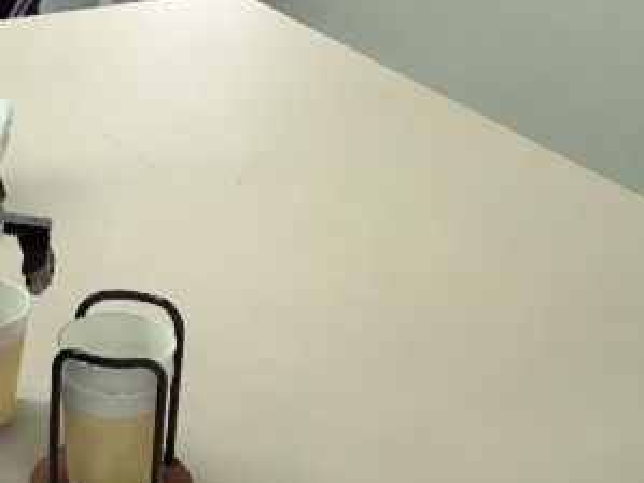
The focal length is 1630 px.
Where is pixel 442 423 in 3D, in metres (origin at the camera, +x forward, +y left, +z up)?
(1.158, -0.085, -0.128)

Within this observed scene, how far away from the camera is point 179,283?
1303 millimetres

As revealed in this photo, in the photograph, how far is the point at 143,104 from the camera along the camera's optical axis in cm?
163.9

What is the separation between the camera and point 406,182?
153.2 centimetres

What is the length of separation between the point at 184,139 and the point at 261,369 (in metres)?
0.429

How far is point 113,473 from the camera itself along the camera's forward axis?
0.999 metres

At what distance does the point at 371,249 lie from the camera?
1.397m

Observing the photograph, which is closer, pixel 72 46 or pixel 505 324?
pixel 505 324

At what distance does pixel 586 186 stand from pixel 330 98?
296 mm

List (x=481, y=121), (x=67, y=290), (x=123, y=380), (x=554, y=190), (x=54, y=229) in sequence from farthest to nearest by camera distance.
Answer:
(x=481, y=121) → (x=554, y=190) → (x=54, y=229) → (x=67, y=290) → (x=123, y=380)

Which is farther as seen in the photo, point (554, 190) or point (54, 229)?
point (554, 190)

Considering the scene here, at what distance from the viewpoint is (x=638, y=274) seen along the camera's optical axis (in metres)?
1.407

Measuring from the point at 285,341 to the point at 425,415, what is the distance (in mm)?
132

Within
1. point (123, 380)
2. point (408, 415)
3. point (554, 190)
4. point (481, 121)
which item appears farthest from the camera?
point (481, 121)

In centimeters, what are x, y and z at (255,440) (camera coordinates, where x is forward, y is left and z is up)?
(111.1, 4.5, -13.6)

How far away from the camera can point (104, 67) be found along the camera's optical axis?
172.1 cm

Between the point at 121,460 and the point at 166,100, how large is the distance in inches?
28.24

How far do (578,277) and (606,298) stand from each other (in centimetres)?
3.9

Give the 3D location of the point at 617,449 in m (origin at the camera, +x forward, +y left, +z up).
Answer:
(1.153, -0.205, -0.144)

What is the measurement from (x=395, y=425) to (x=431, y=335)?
0.140m

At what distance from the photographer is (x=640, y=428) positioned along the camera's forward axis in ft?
3.881

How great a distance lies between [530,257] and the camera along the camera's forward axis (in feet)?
4.641

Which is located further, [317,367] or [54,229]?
[54,229]
